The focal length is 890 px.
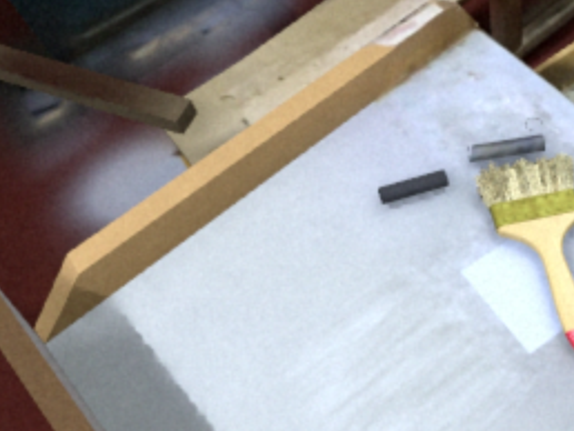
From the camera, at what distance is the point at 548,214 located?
2.427 feet

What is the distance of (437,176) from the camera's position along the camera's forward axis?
0.776 m

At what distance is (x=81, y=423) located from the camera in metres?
0.585

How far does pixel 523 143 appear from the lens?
0.783 meters

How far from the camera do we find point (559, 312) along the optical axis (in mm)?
694
